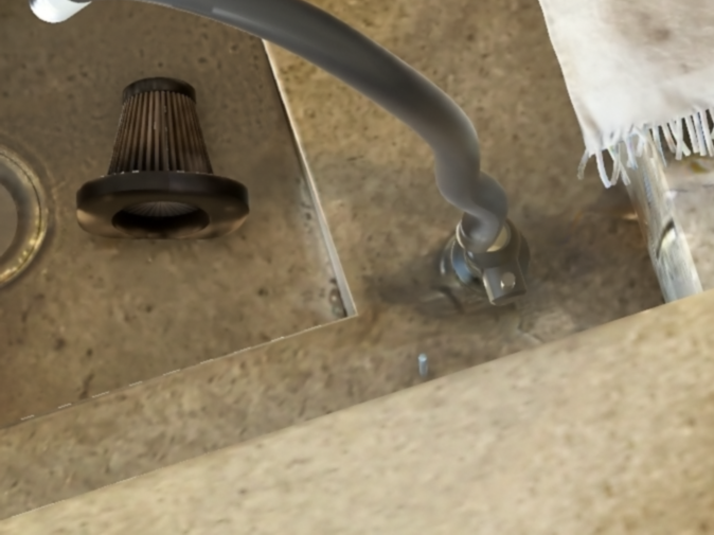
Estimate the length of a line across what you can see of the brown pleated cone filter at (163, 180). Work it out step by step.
Actual size ≈ 10.3 cm
Opposite edges: (163, 76), (163, 239)
Size in pixels = 239 - 76 = 163 px
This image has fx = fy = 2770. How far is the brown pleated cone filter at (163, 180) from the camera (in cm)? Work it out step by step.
Depth = focal length * actual size / size in pixels = 2770 * 10.3 / 163 = 175.0 cm
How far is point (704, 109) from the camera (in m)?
1.463
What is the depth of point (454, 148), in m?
1.260
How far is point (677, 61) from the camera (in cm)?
146.6
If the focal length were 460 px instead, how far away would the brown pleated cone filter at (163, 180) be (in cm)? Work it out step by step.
Depth = focal length * actual size / size in pixels = 460 * 10.3 / 163 = 29.1 cm
